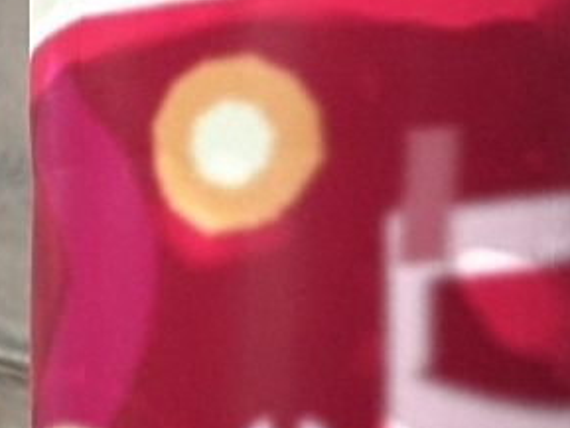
Prompt: How far does the camera sit from point (344, 131)? A rough figure will do.
Response: Approximately 11 cm

Prompt: Report the depth value at point (50, 352). A rough figure will do.
Response: Approximately 12 cm

Prompt: If you stretched a string from point (198, 304) straight to point (91, 271), how long would it be? A rough figure will do.
Response: Approximately 1 cm

Prompt: How far away from the viewer does point (198, 304) sit? A rough figure will do.
Response: Approximately 11 cm

